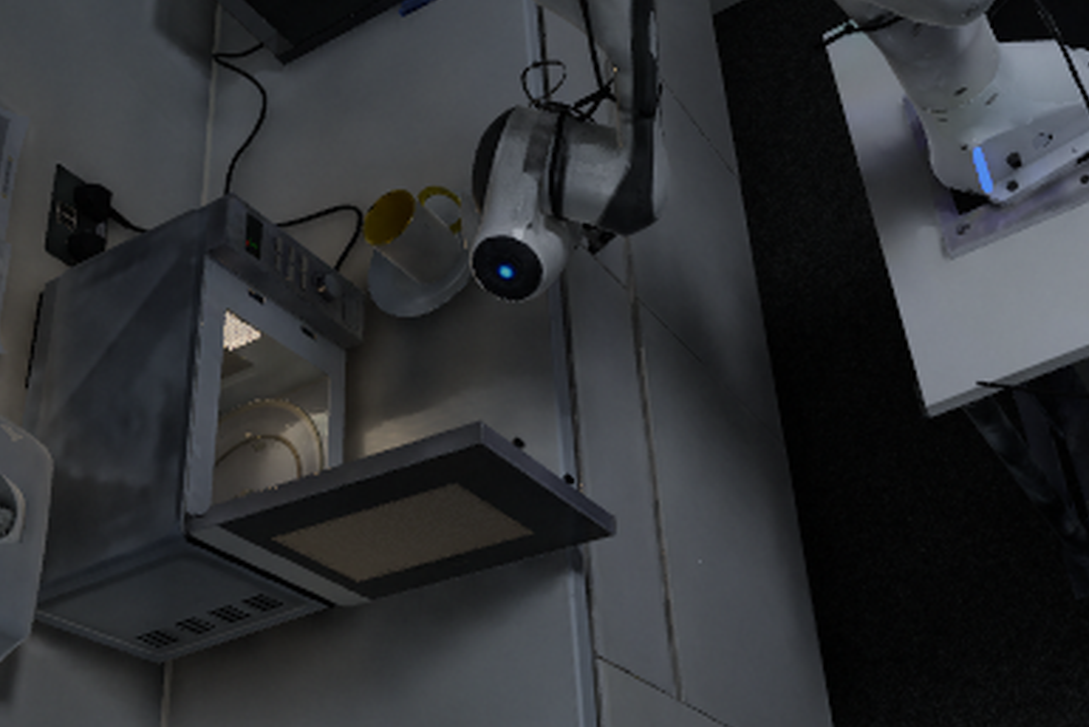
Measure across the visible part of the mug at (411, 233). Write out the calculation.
Physical size ≈ 10.0 cm
Endpoints: (411, 195), (411, 276)
Apparent size = 276 − 195 = 81 px
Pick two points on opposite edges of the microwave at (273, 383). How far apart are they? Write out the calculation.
Physical size ≈ 48.8 cm
Endpoints: (221, 195), (334, 602)
Apparent size = √((334 − 221)² + (602 − 195)²) = 422 px
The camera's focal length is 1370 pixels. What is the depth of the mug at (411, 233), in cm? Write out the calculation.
Distance from the camera = focal length × physical size ÷ apparent size = 1370 × 10.0 ÷ 81 = 169.1 cm
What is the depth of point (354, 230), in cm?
185.9
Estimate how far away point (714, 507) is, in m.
1.929
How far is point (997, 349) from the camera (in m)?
1.514
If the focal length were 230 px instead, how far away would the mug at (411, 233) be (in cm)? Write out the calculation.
Distance from the camera = focal length × physical size ÷ apparent size = 230 × 10.0 ÷ 81 = 28.4 cm
